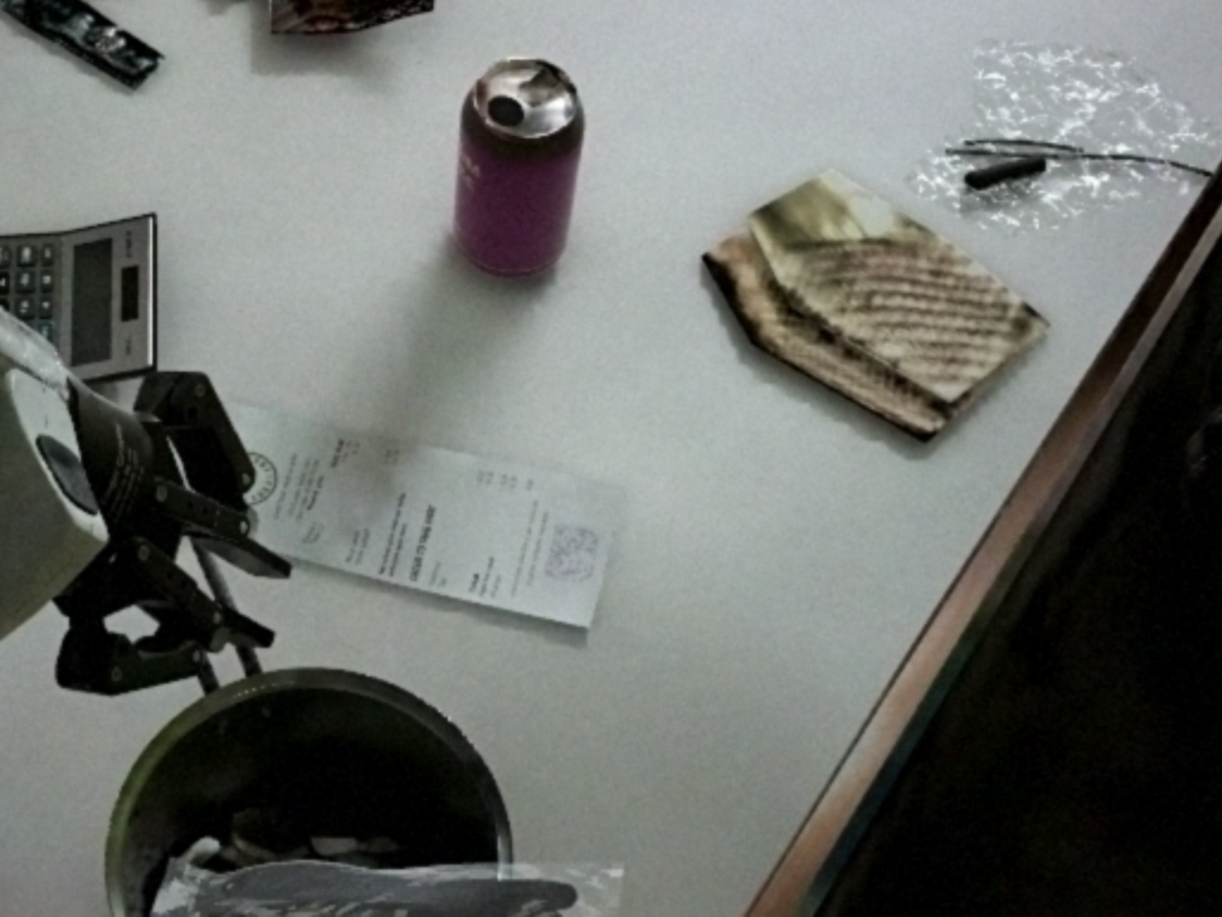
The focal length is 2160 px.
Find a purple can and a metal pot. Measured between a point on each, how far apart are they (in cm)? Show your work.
Purple can: pixel (499, 229), depth ≈ 116.5 cm
Metal pot: pixel (229, 753), depth ≈ 99.2 cm
Difference in the image plane ≈ 28.6 cm
Depth difference = 116.5 - 99.2 = 17.3 cm
Total distance = √(difference in the image plane² + depth difference²) = √(28.6² + 17.3²) = 33.4 cm
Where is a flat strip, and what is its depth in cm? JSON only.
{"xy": [98, 32], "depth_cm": 129.6}
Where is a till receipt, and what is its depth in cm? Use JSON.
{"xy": [398, 501], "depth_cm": 112.7}
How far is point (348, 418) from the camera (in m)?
1.16
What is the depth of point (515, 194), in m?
1.14
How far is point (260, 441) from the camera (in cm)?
114.5
